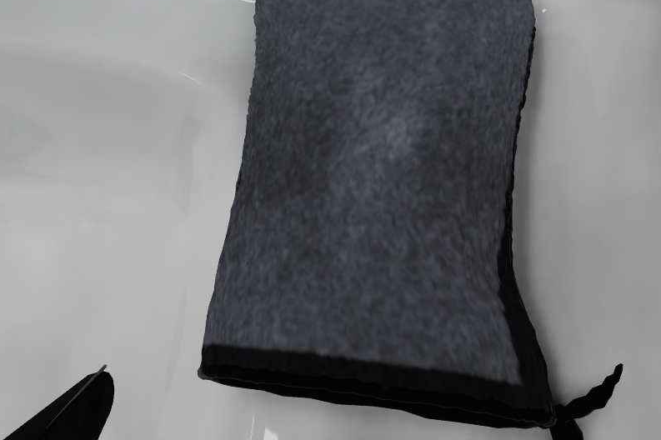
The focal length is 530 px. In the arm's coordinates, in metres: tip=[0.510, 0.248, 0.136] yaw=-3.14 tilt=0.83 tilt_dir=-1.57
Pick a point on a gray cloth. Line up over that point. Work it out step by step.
Gray cloth: pixel (423, 252)
Going straight down, the gripper lands at: (421, 353)
Error right in the image ≈ 0.001 m
Error up in the image ≈ 0.025 m
Image right, in the arm's axes = (cos(yaw), sin(yaw)) = (cos(-3.14), sin(-3.14)) = (-1.000, -0.002)
Image up, in the arm's axes = (-sin(yaw), cos(yaw)) = (0.002, -1.000)
Move = error right * image right + error up * image up = 0.001 * (-1.000, -0.002) + 0.025 * (0.002, -1.000) = (-0.001, -0.025) m
Target = tip + move = (0.510, 0.248) + (-0.001, -0.025) = (0.509, 0.223) m
Length of the move = sqrt((-0.001)^2 + (-0.025)^2) = 0.025 m
Lined up already (within 0.02 m)? 0.025 >= 0.02, so no
